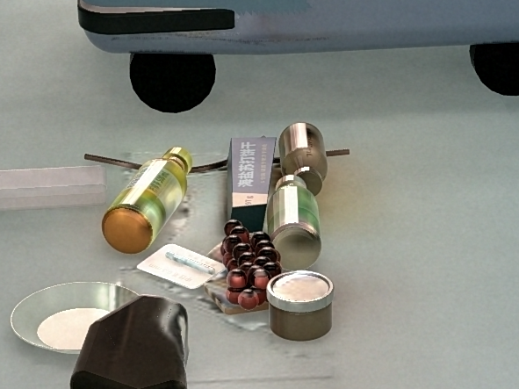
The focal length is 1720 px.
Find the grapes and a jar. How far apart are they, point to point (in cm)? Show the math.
Grapes: pixel (254, 272), depth ≈ 187.9 cm
Jar: pixel (299, 306), depth ≈ 181.4 cm
Offset across the image ≈ 5.9 cm
Depth offset = 187.9 − 181.4 = 6.5 cm
Total distance = √(offset across the image² + depth offset²) = √(5.9² + 6.5²) = 8.8 cm
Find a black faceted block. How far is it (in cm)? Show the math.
Position in the image: (138, 358)
Edge pixels: (72, 373), (185, 373)
Apparent span = 185 − 72 = 113 px
Actual span ≈ 11.0 cm
Depth = focal length × actual span ÷ apparent span = 1720 × 11.0 ÷ 113 = 167.4 cm
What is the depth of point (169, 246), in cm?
202.9
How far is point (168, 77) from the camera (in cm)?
237.2
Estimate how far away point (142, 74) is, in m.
2.367
